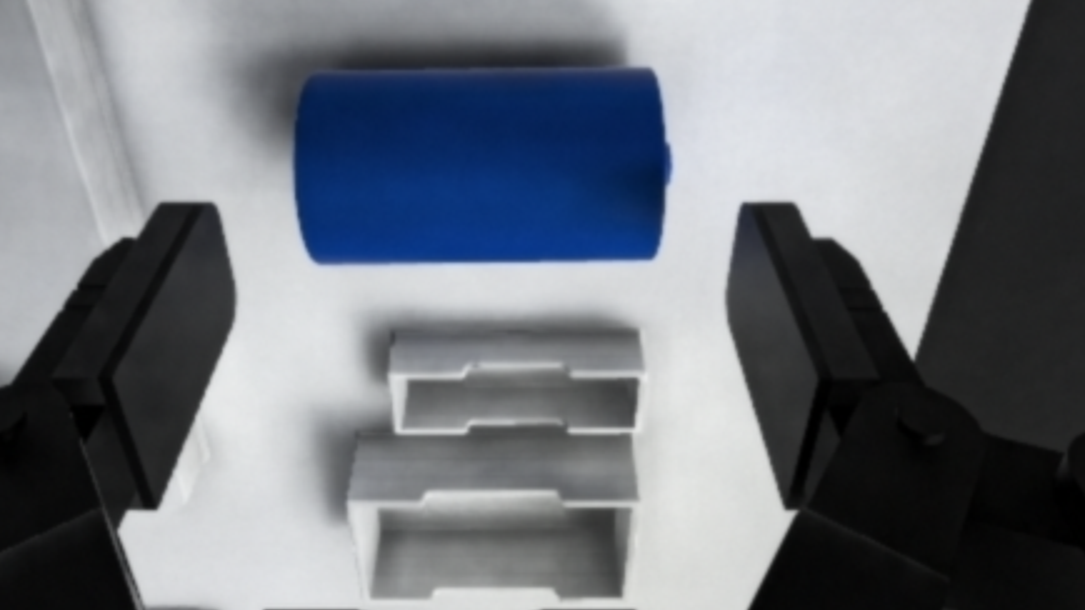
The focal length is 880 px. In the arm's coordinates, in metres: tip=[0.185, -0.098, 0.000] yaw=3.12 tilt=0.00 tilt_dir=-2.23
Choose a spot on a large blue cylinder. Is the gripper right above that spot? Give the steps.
Large blue cylinder: pixel (606, 143)
Going straight down, the gripper lands at: (481, 219)
Offset right in the image ≈ 0.020 m
Offset up in the image ≈ 0.011 m
Image right, in the arm's axes = (cos(yaw), sin(yaw)) = (cos(3.12), sin(3.12)) = (-1.000, 0.022)
Image up, in the arm's axes = (-sin(yaw), cos(yaw)) = (-0.022, -1.000)
Move = offset right × image right + offset up × image up = 0.020 × (-1.000, 0.022) + 0.011 × (-0.022, -1.000) = (-0.020, -0.011) m
New position = tip + move = (0.185, -0.098) + (-0.020, -0.011) = (0.165, -0.109) m
Length of the move = √((-0.020)² + (-0.011)²) = 0.023 m
Lined up (within 0.02 m)? 0.023 ≥ 0.02, so no
